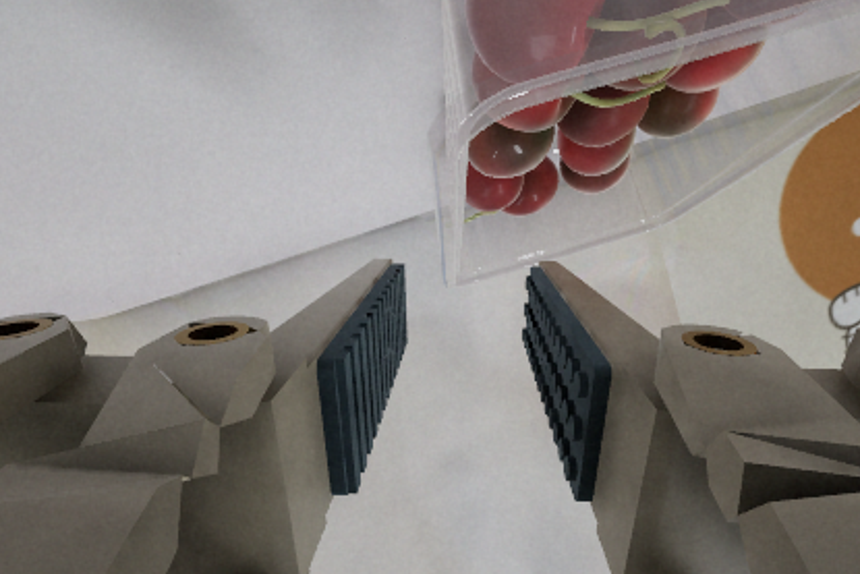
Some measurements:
(1) Robot, how far forward along the tool axis is the point at 88,287 from your fingertips (inches)?
Solution: Close to 4.6 in.
(2) Give the fingertip-relative position of the point at 177,77, gripper frame. (Unit: inches)
Solution: It's 2.8 in to the left, 2.0 in up and 1.2 in forward.
(3) If I wanted my jaws lined up with the point at 88,287, how far would I slide sideways (inches)?
Solution: My estimate is 7.4 in to the left.
